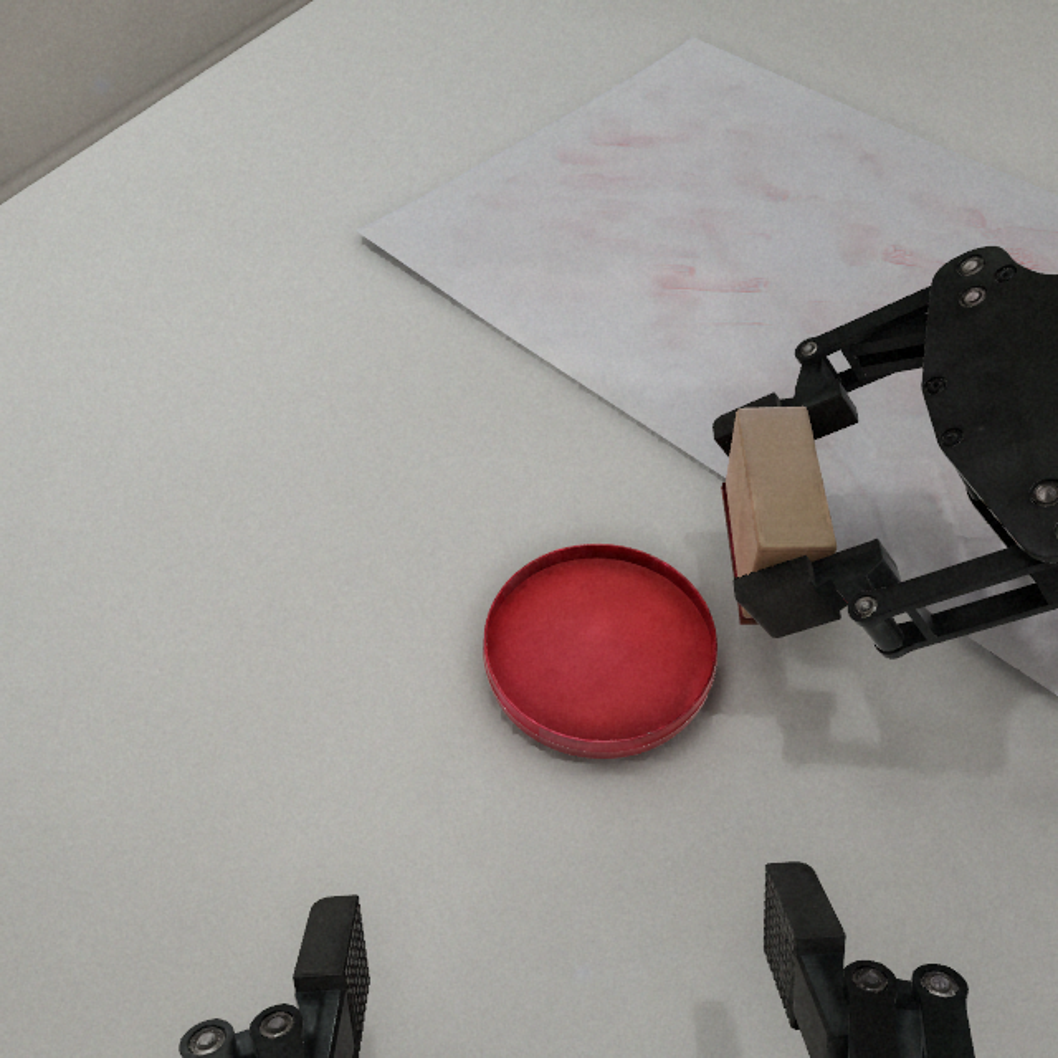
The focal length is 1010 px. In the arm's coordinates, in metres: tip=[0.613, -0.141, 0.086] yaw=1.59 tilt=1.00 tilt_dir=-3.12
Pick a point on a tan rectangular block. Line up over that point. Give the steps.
Tan rectangular block: pixel (774, 486)
Going straight down, the gripper lands at: (563, 1018)
Error right in the image ≈ 0.058 m
Error up in the image ≈ 0.098 m
Image right, in the arm's axes = (cos(yaw), sin(yaw)) = (cos(1.59), sin(1.59)) = (-0.019, 1.000)
Image up, in the arm's axes = (-sin(yaw), cos(yaw)) = (-1.000, -0.019)
Move = error right · image right + error up · image up = 0.058 · (-0.019, 1.000) + 0.098 · (-1.000, -0.019) = (-0.099, 0.056) m
Goal = tip + move = (0.613, -0.141) + (-0.099, 0.056) = (0.514, -0.085) m
Distance to move = √((-0.099)² + 0.056²) = 0.114 m
Lined up to begin with (within 0.02 m)? 0.114 ≥ 0.02, so no
